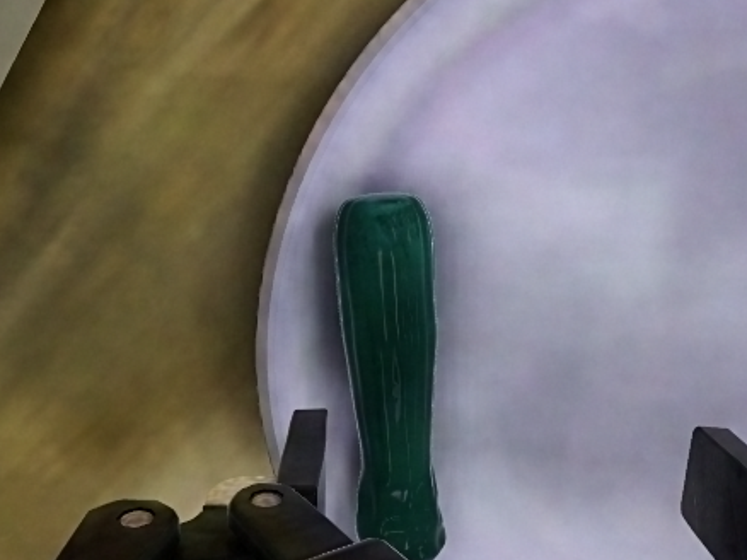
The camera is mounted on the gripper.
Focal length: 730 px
How far above or below the gripper's pointing line does the spot at pixel (26, 144) sit in the in-hand camera? -> Around 63 mm up, I think.
Can you confirm the jaws are lined up with the toy zucchini at (393, 405) to within 40 mm? -> yes
How far apart sideways are the gripper tips and the spot at pixel (26, 144), and in what direction? -> Close to 123 mm to the left.
So is the spot at pixel (23, 280) closer to the fingertips, or the spot at pixel (210, 294)? -> It's the spot at pixel (210, 294).
What's the forward offset of the toy zucchini at (393, 405) from the fingertips along the tool axis? -> Roughly 18 mm.
How far does the hand have to reach forward to get level with the spot at pixel (26, 144)? -> Approximately 45 mm.
